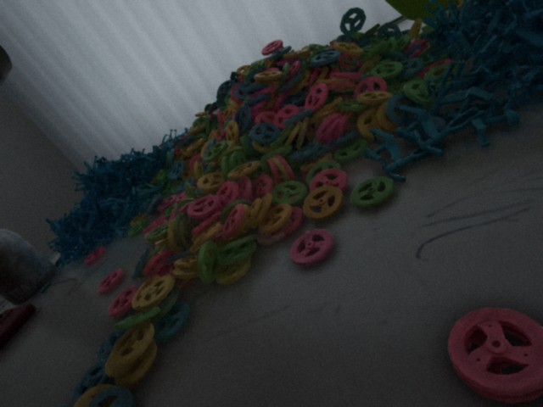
how far between the green disc at [358, 203] and the spot at [5, 239]
roughly 46.8 centimeters
Distance from the spot at [25, 281] to the spot at [289, 108]?
Approximately 41.5 centimeters.
Not the pixel distance, the real one: how far is the pink wheel at [533, 356] from the spot at [179, 155]?
Around 48.5 centimeters, point to point.
How long would a straight line from the spot at [478, 7] to the spot at [142, 206] be?
Roughly 43.7 centimeters in a straight line.
Tell me which of the green disc at [358, 203] and the pink wheel at [533, 356] is more distant from the lens.
The green disc is further away.
The spot at [478, 7] — depth?
Roughly 31.5 centimeters from the viewpoint.
Work out whether the spot at [179, 155] or the spot at [439, 147] is the more distant one.
The spot at [179, 155] is further away.
distance camera the spot at [25, 281]
45.6 centimeters, roughly.
